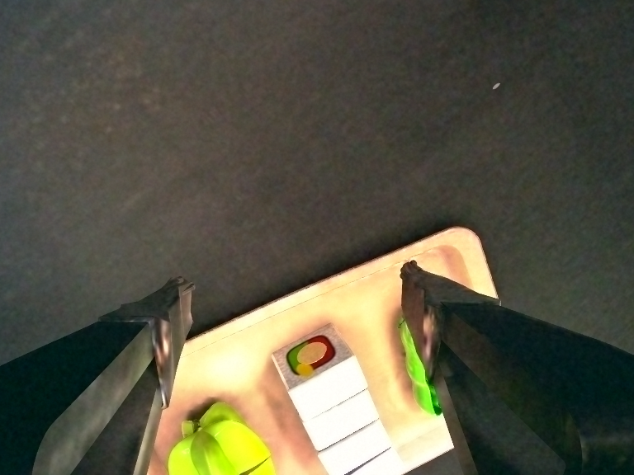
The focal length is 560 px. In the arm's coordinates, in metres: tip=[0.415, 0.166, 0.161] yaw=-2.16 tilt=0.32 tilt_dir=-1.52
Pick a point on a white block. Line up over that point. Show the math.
White block: at (323, 432)
Spot straight below the gripper: (220, 167)
Gap right in the picture ≈ 0.038 m
Gap up in the picture ≈ -0.130 m
Picture right, in the arm's axes = (cos(yaw), sin(yaw)) = (cos(-2.16), sin(-2.16)) = (-0.556, -0.831)
Picture up, in the arm's axes = (-sin(yaw), cos(yaw)) = (0.831, -0.556)
Move = gap right · picture right + gap up · picture up = 0.038 · (-0.556, -0.831) + (-0.130) · (0.831, -0.556) = (-0.129, 0.041) m
New position = tip + move = (0.415, 0.166) + (-0.129, 0.041) = (0.286, 0.207) m
Distance to move = √((-0.129)² + 0.041²) = 0.135 m
Lined up before moving (within 0.02 m)? 0.135 ≥ 0.02, so no
